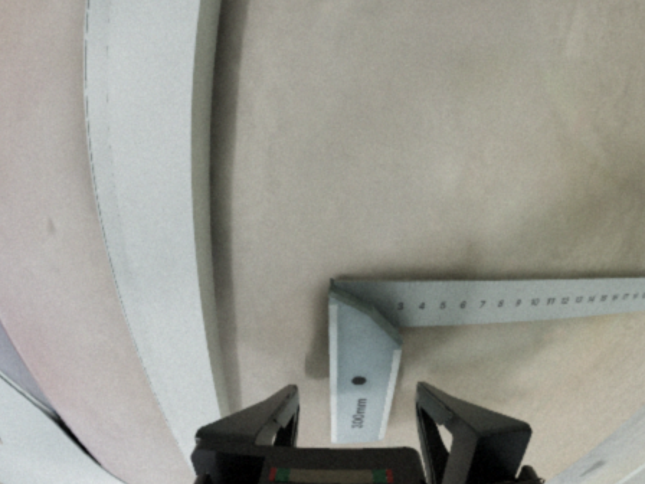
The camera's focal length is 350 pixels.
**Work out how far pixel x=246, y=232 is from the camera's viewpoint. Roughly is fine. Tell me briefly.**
5 in or so.

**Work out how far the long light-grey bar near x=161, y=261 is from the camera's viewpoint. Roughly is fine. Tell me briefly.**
5 in from the camera.

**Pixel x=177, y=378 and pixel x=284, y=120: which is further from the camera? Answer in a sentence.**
Pixel x=177, y=378 is further away.

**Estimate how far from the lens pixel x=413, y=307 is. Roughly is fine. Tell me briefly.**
About 6 in from the camera.

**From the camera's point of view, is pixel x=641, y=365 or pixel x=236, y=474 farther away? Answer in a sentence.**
Pixel x=641, y=365 is further away.

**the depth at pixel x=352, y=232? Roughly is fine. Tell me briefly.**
Approximately 5 in.

